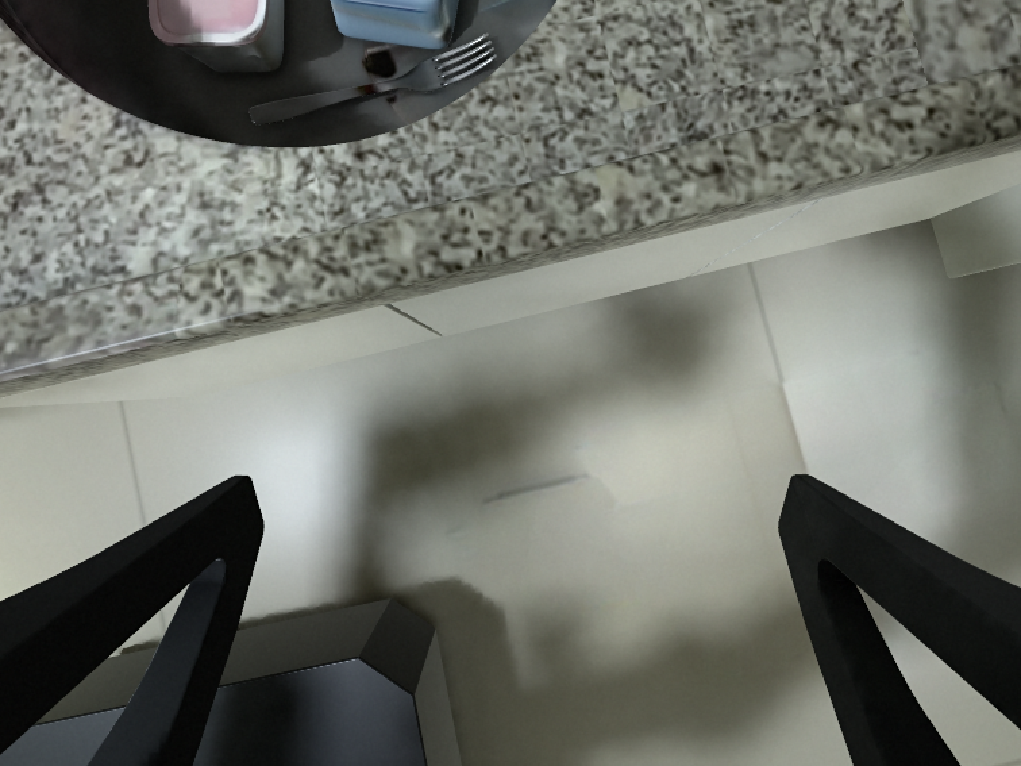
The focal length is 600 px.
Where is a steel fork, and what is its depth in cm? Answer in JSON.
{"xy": [264, 114], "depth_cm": 38.9}
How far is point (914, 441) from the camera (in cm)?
103.1
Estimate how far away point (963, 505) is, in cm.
102.2
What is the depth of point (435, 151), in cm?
25.9
